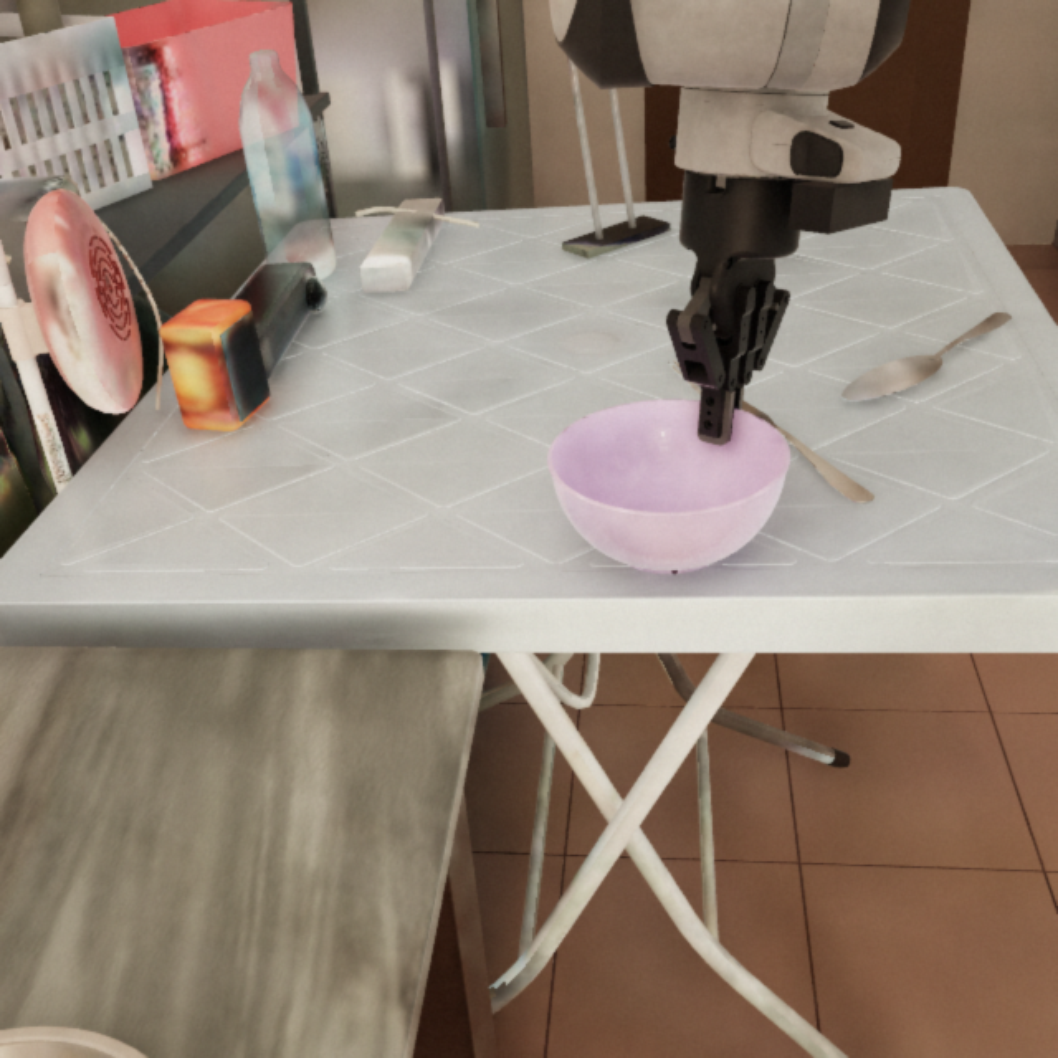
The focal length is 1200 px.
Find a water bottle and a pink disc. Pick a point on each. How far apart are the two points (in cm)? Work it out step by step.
Water bottle: at (262, 116), depth ≈ 117.6 cm
Pink disc: at (61, 258), depth ≈ 85.0 cm
Offset in the image plane ≈ 22.4 cm
Depth offset = 117.6 − 85.0 = 32.6 cm
Distance = √(offset in the image plane² + depth offset²) = √(22.4² + 32.6²) = 39.6 cm
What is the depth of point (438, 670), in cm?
69.4
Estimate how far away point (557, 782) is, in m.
1.68
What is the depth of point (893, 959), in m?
1.40
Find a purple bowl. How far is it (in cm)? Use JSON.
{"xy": [622, 490], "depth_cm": 81.4}
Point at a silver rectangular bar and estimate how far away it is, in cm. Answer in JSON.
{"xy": [402, 253], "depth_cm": 124.4}
